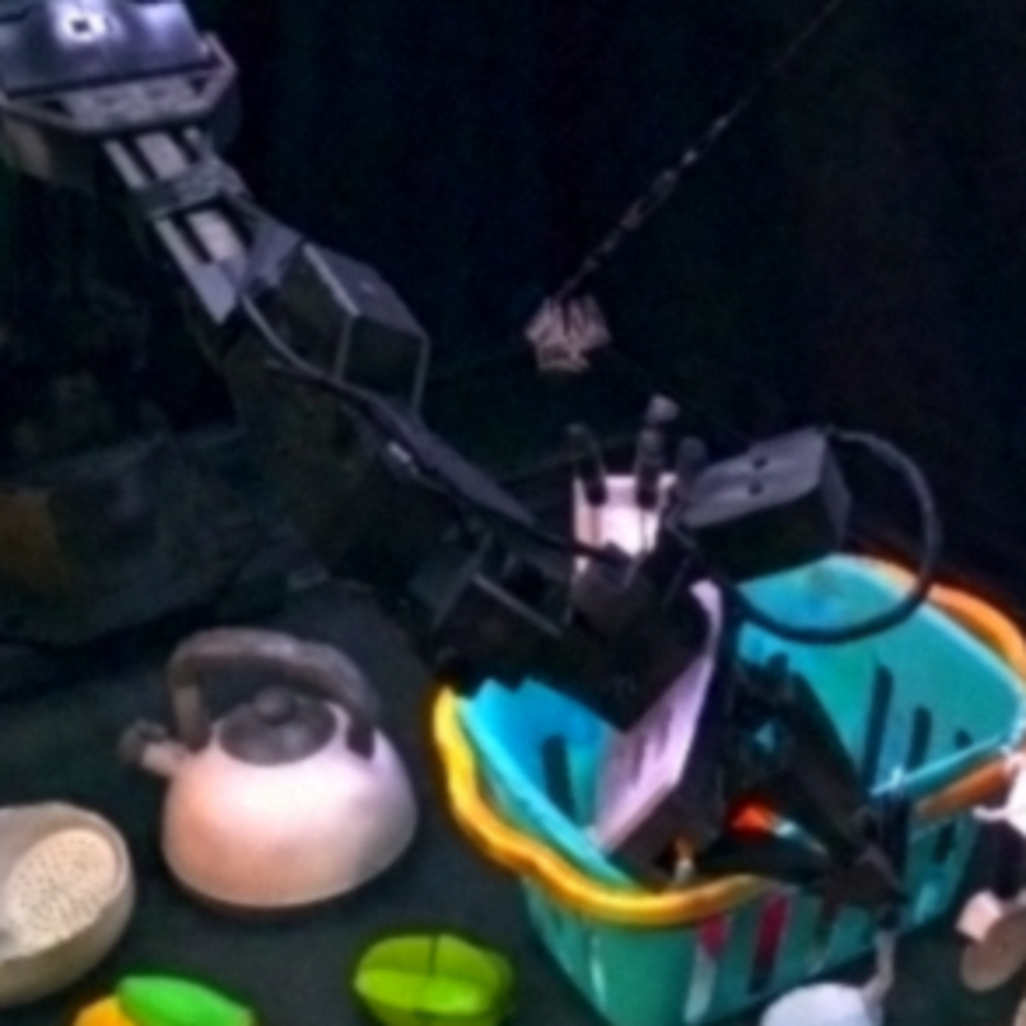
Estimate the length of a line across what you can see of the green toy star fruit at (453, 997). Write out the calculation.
Physical span ≈ 3.5 cm
Edges: (424, 987), (500, 1015)
Span in the image = sqrt((500 - 424)^2 + (1015 - 987)^2) = 81 px
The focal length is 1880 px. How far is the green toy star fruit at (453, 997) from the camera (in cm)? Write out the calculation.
Depth = focal length * physical span / span in the image = 1880 * 3.5 / 81 = 81.2 cm
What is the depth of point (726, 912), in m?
0.767
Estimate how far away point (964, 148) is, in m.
1.049
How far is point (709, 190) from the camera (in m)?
1.268
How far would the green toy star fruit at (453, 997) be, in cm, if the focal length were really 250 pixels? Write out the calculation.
Depth = focal length * physical span / span in the image = 250 * 3.5 / 81 = 10.8 cm
